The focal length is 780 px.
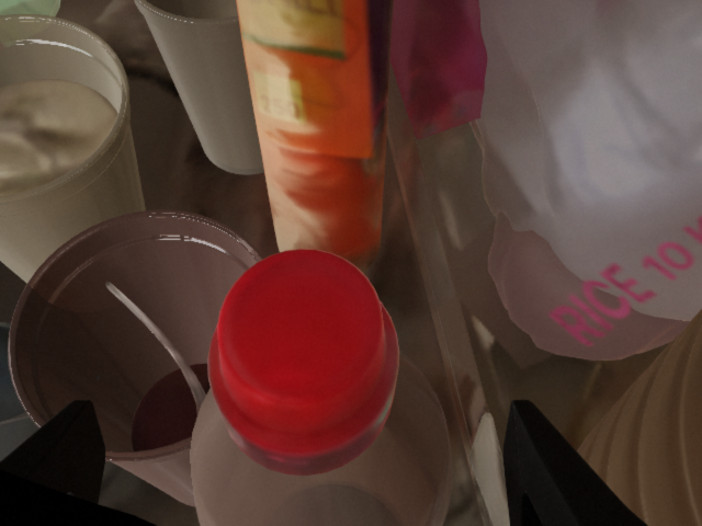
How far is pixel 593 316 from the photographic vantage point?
45.7 cm

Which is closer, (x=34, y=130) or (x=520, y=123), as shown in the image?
(x=34, y=130)

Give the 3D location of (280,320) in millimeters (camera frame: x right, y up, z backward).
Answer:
(-11, -9, -124)

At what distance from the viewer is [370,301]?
0.12 m

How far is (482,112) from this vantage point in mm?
480

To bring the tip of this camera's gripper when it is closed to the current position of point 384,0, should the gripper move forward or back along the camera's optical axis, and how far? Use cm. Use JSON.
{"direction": "forward", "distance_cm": 13.8}

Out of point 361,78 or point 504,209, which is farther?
point 504,209

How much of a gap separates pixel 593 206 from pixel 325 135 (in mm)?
152

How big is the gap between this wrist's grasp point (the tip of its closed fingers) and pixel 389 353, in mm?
19

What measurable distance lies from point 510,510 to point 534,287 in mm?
351

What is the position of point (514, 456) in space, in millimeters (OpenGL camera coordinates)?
(27, -31, -126)

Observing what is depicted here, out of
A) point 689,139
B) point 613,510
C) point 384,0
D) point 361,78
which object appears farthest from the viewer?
point 689,139

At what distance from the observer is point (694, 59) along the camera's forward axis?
11.90 inches

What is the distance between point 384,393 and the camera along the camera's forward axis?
0.13 m

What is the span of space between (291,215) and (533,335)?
203mm

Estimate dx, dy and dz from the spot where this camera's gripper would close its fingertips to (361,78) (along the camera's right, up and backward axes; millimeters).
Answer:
(12, 97, -160)

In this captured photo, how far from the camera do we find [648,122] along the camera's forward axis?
0.33 m

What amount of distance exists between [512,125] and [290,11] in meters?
0.23

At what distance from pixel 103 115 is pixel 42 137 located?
3.0cm

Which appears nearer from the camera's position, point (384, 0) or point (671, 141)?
point (384, 0)

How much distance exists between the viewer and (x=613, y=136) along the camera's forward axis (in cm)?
34.8

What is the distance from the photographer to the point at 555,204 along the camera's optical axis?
1.340 feet

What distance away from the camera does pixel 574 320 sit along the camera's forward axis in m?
0.46

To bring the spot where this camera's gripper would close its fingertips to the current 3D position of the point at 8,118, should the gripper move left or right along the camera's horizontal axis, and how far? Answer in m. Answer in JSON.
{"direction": "left", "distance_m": 0.154}

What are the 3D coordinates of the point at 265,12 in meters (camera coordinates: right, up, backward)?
(-0.029, 0.085, -0.264)

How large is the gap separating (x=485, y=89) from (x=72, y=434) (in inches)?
15.57

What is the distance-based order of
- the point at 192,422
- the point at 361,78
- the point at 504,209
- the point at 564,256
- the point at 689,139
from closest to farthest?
the point at 361,78 → the point at 689,139 → the point at 192,422 → the point at 564,256 → the point at 504,209
